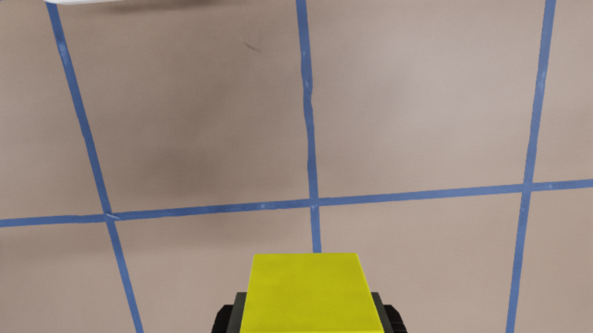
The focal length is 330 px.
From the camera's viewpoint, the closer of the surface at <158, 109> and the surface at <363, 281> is the surface at <363, 281>.
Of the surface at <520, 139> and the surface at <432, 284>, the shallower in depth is the surface at <520, 139>.
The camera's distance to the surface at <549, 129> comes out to 0.353 m.
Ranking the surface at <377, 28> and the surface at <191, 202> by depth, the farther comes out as the surface at <191, 202>.
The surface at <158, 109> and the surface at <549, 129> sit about 0.413 m from each other.
